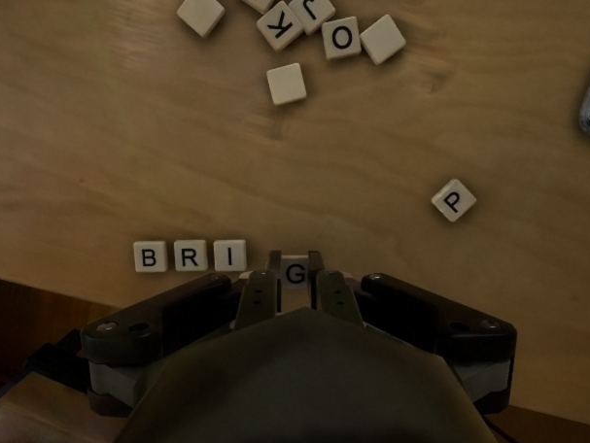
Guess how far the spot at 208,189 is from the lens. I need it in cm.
21.6
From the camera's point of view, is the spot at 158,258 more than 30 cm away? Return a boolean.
false
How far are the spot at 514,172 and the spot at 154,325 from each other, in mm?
210
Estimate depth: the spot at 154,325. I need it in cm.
10.8
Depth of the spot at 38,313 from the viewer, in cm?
106.4
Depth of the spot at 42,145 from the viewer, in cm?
21.1
